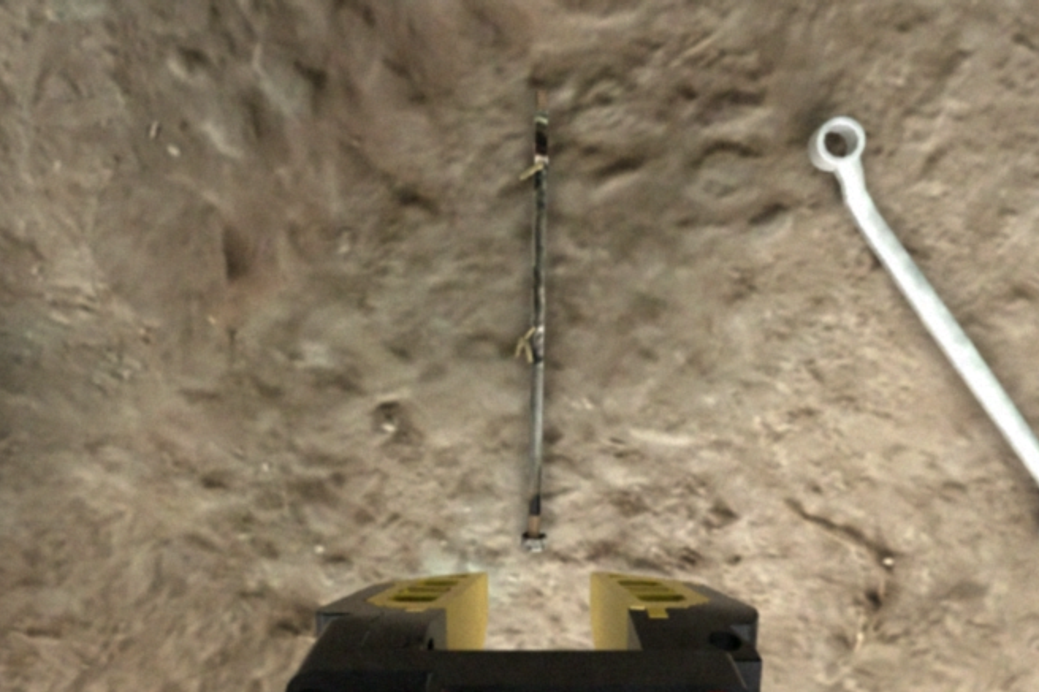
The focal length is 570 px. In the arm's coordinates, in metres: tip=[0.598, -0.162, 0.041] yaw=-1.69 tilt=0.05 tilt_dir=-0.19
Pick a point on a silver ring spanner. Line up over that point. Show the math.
Silver ring spanner: at (993, 398)
Where the gripper would land: (539, 517)
Gap right in the image: about 0.179 m
Gap up in the image: about 0.052 m
Image right, in the arm's axes = (cos(yaw), sin(yaw)) = (cos(-1.69), sin(-1.69)) = (-0.119, -0.993)
Image up, in the arm's axes = (-sin(yaw), cos(yaw)) = (0.993, -0.119)
Move = gap right * image right + gap up * image up = 0.179 * (-0.119, -0.993) + 0.052 * (0.993, -0.119) = (0.030, -0.184) m
Goal = tip + move = (0.598, -0.162) + (0.030, -0.184) = (0.628, -0.346) m
Length of the move = sqrt(0.030^2 + (-0.184)^2) = 0.186 m
Lined up already (within 0.02 m)? 0.186 >= 0.02, so no
